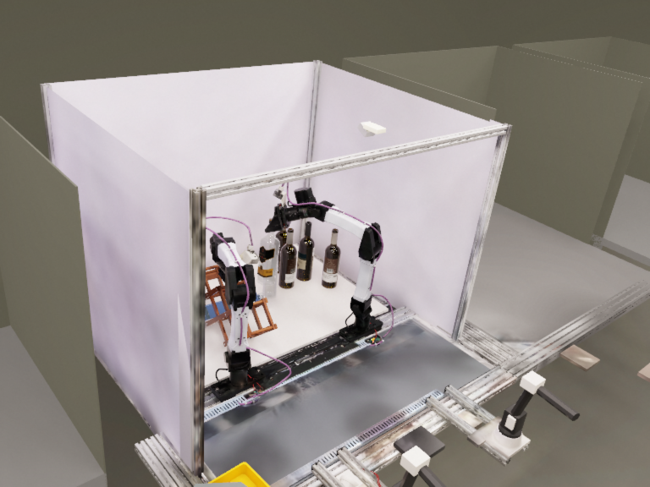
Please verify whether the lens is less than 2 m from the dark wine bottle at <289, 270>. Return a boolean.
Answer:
False
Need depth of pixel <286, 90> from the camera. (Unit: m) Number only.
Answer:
2.85
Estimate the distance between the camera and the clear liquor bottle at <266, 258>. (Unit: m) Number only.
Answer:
2.55
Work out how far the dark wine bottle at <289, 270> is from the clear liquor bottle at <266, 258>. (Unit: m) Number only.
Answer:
0.28
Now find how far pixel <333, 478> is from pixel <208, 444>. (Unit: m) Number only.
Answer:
0.42
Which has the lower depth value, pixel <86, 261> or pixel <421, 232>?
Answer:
pixel <86, 261>
